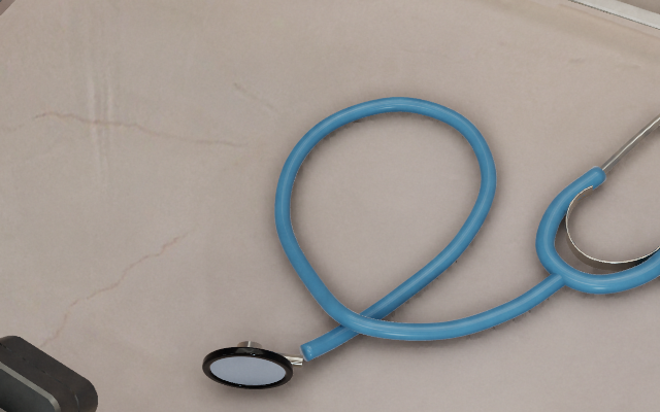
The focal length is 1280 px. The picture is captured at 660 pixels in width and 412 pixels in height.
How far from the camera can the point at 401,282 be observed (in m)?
0.638

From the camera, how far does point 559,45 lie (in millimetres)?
722

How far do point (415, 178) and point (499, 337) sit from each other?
106mm

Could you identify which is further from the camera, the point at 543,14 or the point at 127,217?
the point at 543,14

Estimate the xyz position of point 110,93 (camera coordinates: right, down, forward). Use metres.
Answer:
(-0.126, -0.065, 0.735)

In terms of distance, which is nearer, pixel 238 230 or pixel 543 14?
pixel 238 230

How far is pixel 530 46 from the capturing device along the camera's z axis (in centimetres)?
72.4

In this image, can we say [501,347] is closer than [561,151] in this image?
Yes

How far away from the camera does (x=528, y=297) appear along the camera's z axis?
0.616m

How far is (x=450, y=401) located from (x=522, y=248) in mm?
93

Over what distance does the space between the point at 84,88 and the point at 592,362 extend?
13.03 inches

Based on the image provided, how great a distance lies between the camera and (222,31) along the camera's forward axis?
0.756 meters

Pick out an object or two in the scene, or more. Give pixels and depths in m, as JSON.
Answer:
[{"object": "blue stethoscope", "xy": [257, 366], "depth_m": 0.585}]

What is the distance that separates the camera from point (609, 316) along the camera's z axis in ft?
2.018

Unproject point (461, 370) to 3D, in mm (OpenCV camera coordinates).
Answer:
(62, 78, 606)

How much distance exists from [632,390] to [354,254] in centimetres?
15.3

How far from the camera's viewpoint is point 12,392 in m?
0.396

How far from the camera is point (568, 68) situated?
71.2 centimetres
